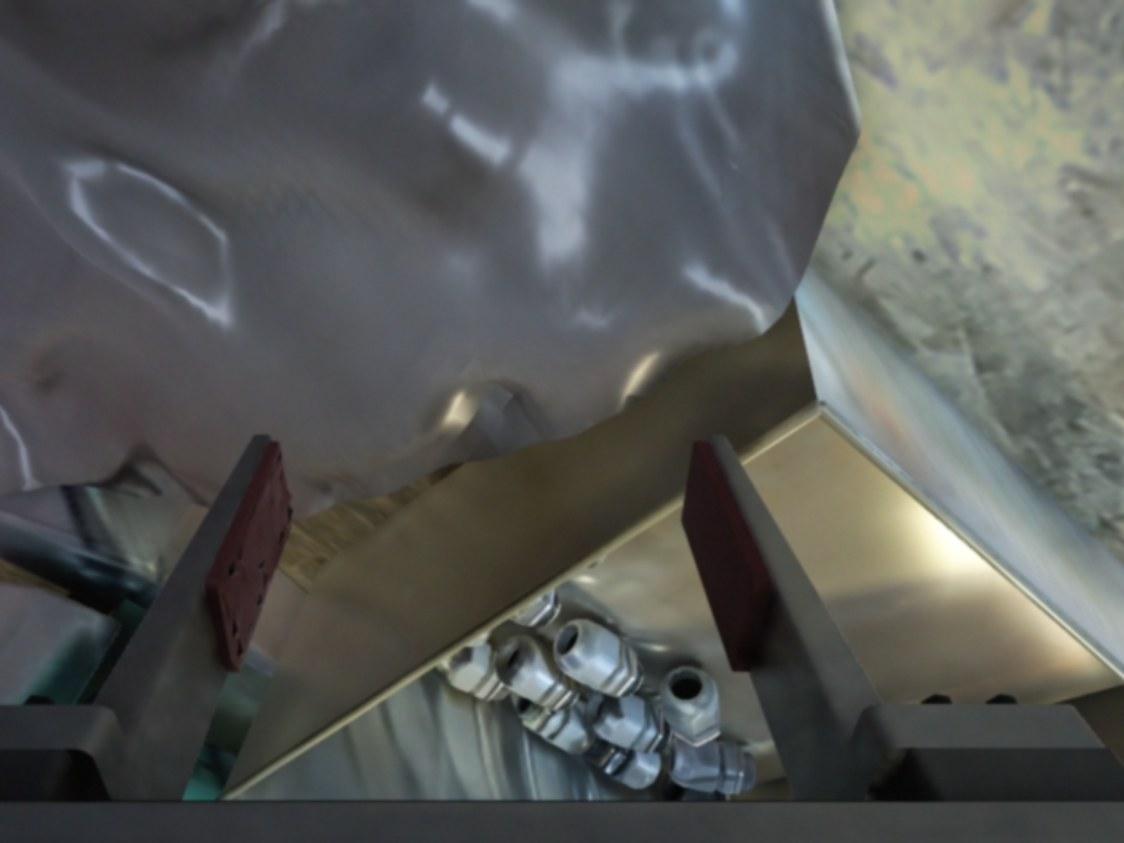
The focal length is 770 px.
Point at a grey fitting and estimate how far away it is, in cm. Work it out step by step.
Position in the image: (700, 695)
Edges: (685, 666), (695, 743)
Span in pixels = sqrt((695 - 685)**2 + (743 - 666)**2) = 78 px
Real span ~ 4.1 cm
Depth = focal length * real span / span in pixels = 770 * 4.1 / 78 = 40.5 cm
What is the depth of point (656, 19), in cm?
20.4
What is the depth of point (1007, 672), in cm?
37.8
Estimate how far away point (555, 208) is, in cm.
22.3
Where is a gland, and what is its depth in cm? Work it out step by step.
Position in the image: (549, 688)
Edges: (498, 652), (579, 693)
Span in pixels = sqrt((579 - 498)**2 + (693 - 652)**2) = 91 px
Real span ~ 5.0 cm
Depth = focal length * real span / span in pixels = 770 * 5.0 / 91 = 42.3 cm
